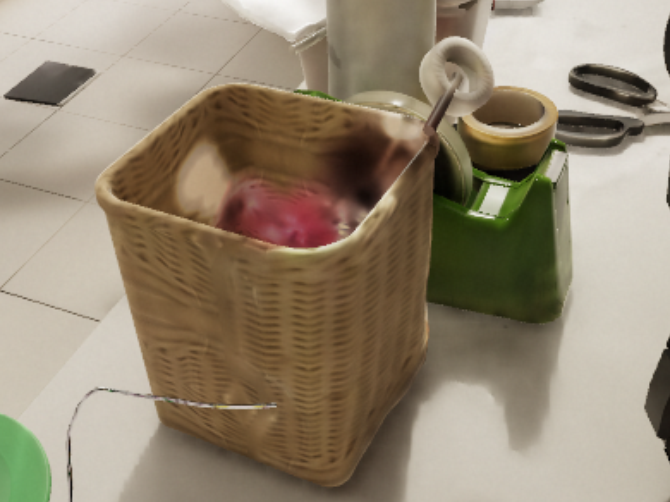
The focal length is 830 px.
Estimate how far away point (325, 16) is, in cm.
55.0
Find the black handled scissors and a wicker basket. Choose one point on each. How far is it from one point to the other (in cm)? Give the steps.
Black handled scissors: at (638, 102), depth ≈ 67.3 cm
Wicker basket: at (227, 243), depth ≈ 33.4 cm
Difference across the image ≈ 32.5 cm
Depth difference = 67.3 - 33.4 = 33.9 cm
Straight-line distance = √(difference across the image² + depth difference²) = √(32.5² + 33.9²) = 47.0 cm
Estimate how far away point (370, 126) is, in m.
0.409
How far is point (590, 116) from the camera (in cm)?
65.8
